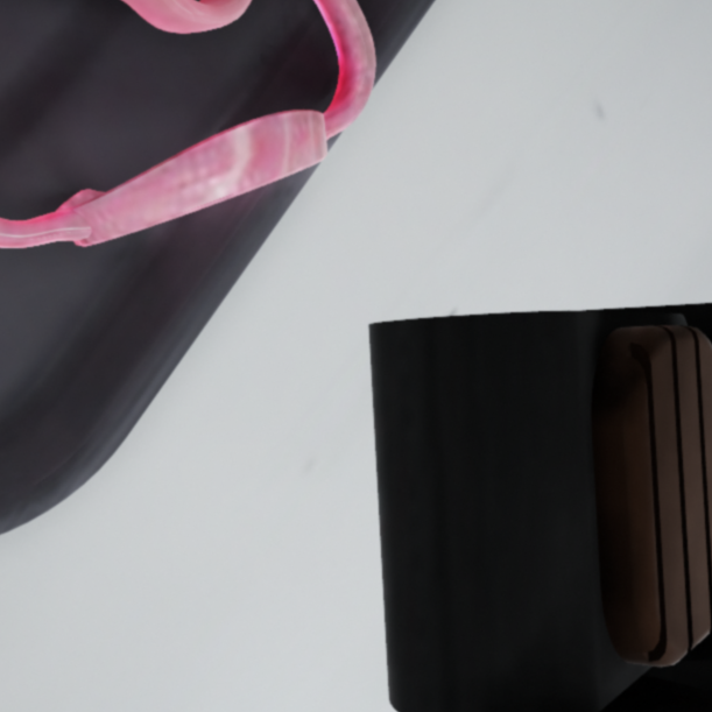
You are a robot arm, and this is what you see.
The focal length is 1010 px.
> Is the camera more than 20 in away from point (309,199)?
No.
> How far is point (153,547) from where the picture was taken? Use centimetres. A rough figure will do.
The depth is 32 cm.
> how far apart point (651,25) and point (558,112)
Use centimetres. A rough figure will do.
About 5 cm.
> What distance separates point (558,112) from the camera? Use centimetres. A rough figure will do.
Roughly 36 cm.
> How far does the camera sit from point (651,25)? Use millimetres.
It's about 371 mm away.
